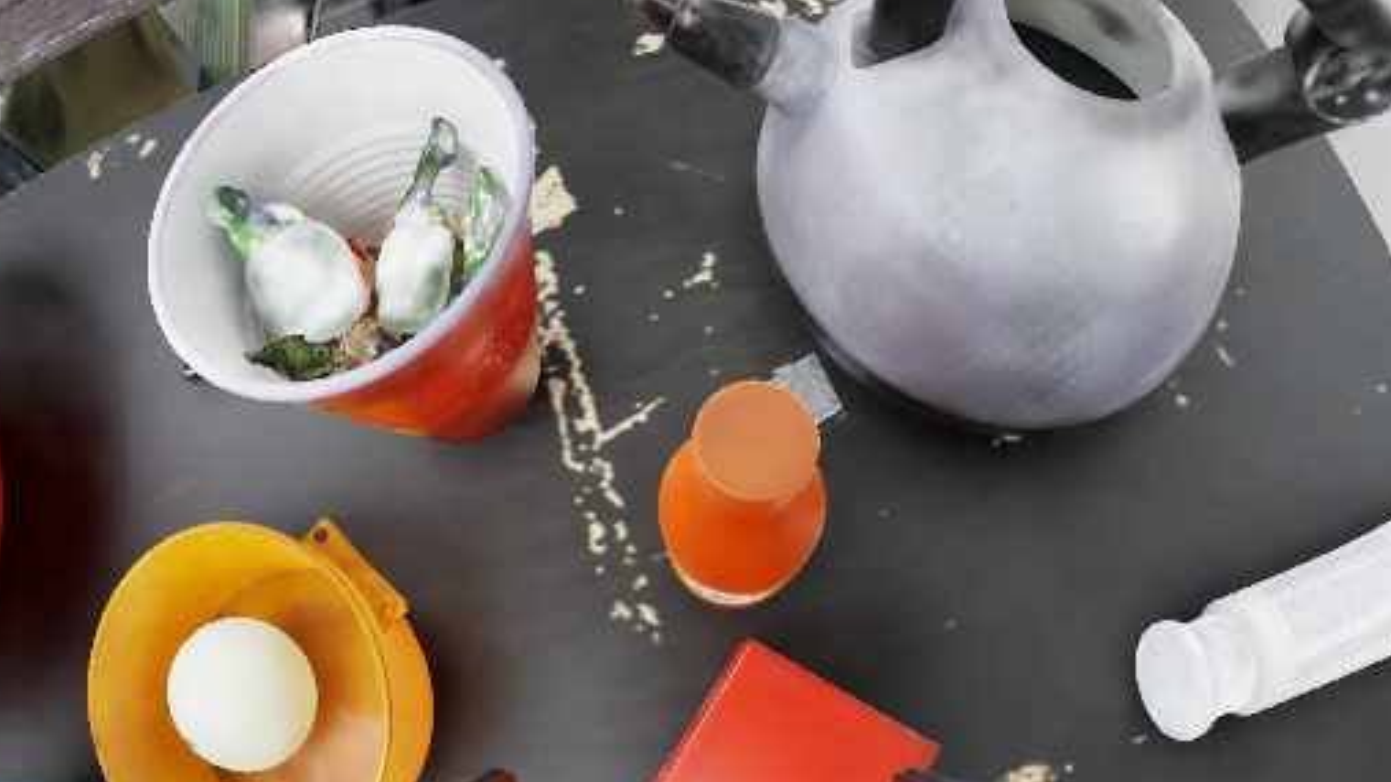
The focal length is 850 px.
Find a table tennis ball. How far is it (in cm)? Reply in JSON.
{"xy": [262, 687], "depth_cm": 17.6}
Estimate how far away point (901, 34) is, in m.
0.16
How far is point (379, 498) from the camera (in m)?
0.23
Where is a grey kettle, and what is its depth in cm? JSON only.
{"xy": [909, 152], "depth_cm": 17.1}
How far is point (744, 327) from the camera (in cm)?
23.7
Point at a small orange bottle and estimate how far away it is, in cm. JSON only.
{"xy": [700, 544], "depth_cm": 14.6}
